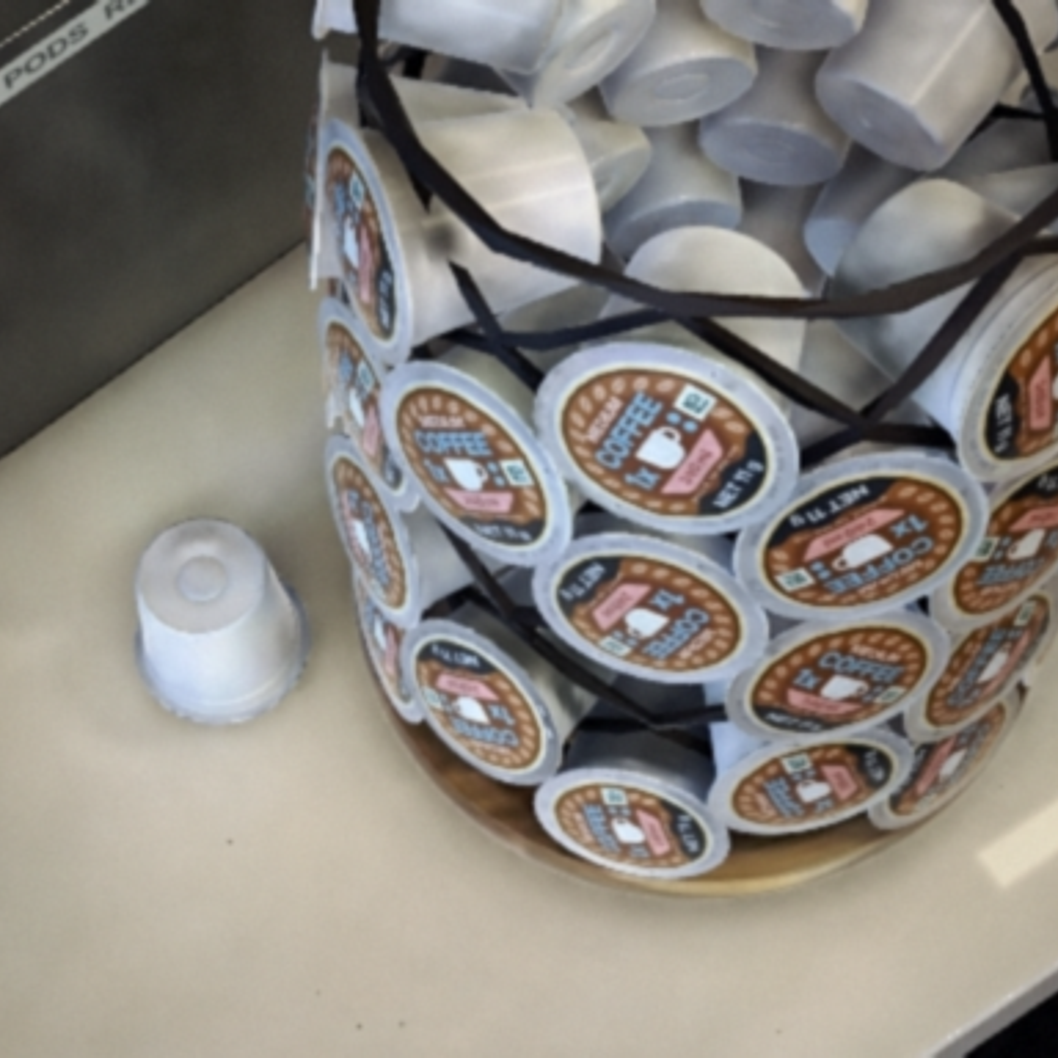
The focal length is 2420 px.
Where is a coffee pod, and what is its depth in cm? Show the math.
Location: (604, 425)
Endpoints: (559, 363), (782, 506)
Size in pixels = √((782 - 559)² + (506 - 363)²) = 265 px
Real size ≈ 5.1 cm
Distance from the camera = focal length · real size / size in pixels = 2420 · 5.1 / 265 = 46.6 cm
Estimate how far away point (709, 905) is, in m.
0.664
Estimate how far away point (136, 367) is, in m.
0.748
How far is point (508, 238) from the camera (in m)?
0.438
